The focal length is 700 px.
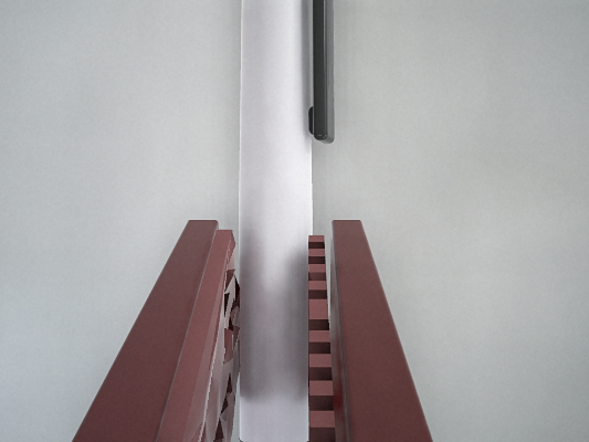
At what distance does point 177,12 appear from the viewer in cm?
12.5

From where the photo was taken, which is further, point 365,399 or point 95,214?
point 95,214

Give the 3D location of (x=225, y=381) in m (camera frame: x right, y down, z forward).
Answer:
(-0.008, 0.018, 0.079)

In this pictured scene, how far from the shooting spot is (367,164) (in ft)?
0.403

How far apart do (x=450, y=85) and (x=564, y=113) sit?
21 mm

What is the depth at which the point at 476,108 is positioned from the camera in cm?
12.3

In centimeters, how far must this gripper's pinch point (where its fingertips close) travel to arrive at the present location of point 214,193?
3.5

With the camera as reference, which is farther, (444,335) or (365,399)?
(444,335)

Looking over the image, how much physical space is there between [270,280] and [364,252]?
0.047ft

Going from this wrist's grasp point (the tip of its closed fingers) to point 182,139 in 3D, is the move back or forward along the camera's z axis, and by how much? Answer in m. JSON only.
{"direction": "forward", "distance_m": 0.030}

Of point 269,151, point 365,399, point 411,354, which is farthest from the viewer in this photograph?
point 411,354

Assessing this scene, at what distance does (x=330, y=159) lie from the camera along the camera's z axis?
123mm

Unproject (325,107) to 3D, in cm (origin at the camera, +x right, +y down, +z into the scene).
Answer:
(0.4, -1.5, 9.1)

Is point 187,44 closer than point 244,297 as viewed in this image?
No

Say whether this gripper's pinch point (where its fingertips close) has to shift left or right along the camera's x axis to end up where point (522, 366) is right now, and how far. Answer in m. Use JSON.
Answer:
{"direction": "right", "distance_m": 0.042}

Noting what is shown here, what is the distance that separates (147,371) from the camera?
0.198 ft

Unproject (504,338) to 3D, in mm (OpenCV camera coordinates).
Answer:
(36, 20, 120)

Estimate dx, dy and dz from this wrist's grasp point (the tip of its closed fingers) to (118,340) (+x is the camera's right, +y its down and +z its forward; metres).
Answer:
(-0.028, 0.010, 0.027)

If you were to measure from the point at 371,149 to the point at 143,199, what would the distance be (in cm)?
4.1

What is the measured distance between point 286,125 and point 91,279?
0.052 m

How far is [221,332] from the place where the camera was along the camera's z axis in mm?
74

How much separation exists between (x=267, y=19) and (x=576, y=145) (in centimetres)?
6.3

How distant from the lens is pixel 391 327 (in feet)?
0.217

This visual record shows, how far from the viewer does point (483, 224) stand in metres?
0.122

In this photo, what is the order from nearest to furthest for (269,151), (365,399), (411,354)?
(365,399), (269,151), (411,354)

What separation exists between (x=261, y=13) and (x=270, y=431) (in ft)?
0.178

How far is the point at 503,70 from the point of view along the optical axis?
0.124 metres
